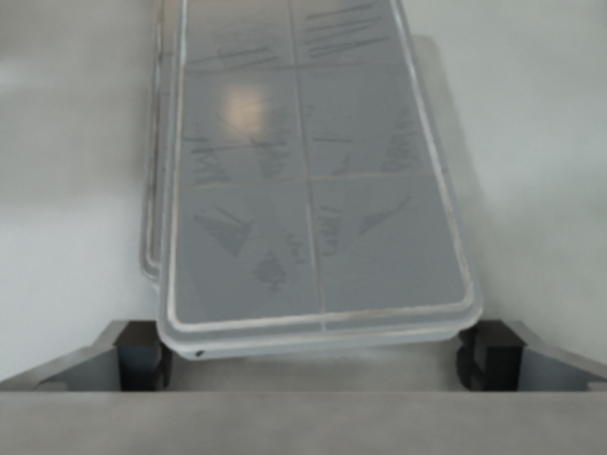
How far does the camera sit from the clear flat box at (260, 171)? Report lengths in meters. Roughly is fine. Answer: around 0.13 meters
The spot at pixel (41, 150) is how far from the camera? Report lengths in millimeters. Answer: around 177 millimeters
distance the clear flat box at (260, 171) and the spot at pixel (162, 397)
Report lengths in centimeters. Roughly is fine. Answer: around 7 centimeters
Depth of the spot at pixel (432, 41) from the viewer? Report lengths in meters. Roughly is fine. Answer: around 0.21 meters
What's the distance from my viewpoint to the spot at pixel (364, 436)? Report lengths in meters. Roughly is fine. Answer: around 0.07 meters
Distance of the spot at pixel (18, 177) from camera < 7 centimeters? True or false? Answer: false
